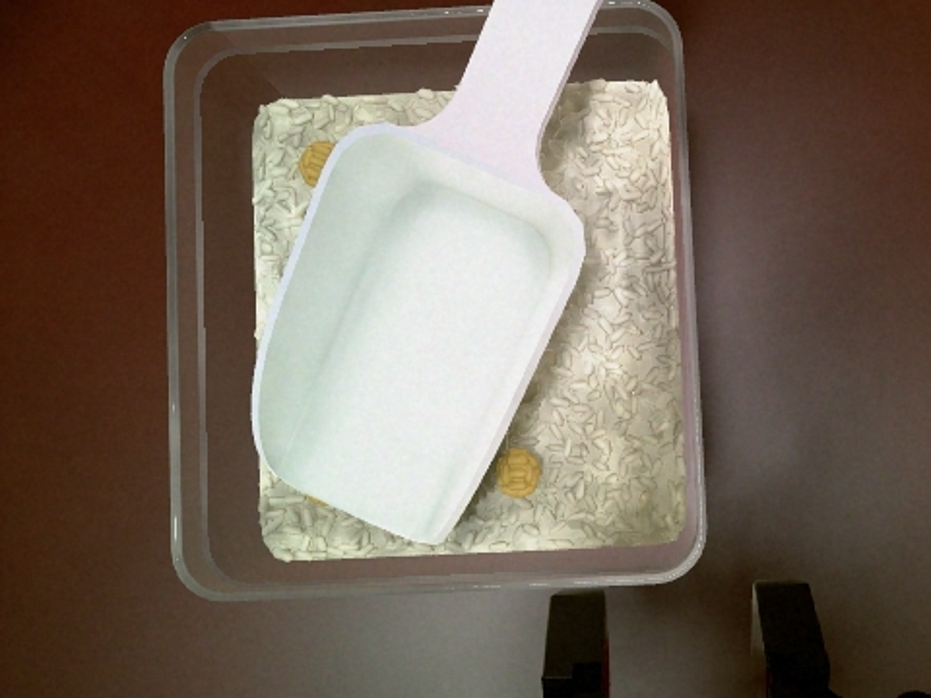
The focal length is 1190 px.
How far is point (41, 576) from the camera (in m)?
0.349
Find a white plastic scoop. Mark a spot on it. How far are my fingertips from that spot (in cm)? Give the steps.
Where the fingertips would meet: at (679, 617), depth ~ 18.2 cm
White plastic scoop: at (363, 369), depth ~ 25.2 cm
Forward = object depth - fingertip depth = 25.2 - 18.2 = 7.0 cm
Right of the fingertips ~ -6.4 cm
Down from the fingertips ~ -3.7 cm
Straight-line distance = sqrt(forward**2 + right**2 + down**2) = sqrt(7.0**2 + (-6.4)**2 + (-3.7)**2) = 10.2 cm
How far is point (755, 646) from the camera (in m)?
0.177
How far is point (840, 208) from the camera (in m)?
0.348
